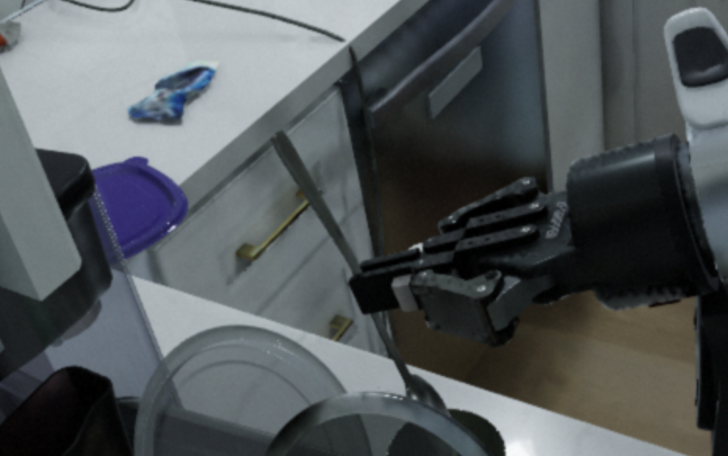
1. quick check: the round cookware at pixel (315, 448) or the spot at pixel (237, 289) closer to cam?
the round cookware at pixel (315, 448)
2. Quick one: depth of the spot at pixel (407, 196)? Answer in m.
1.50 metres
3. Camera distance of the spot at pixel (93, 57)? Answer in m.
1.36 metres
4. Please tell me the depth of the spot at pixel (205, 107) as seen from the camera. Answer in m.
1.17 metres
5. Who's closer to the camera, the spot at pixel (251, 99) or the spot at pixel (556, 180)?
the spot at pixel (251, 99)
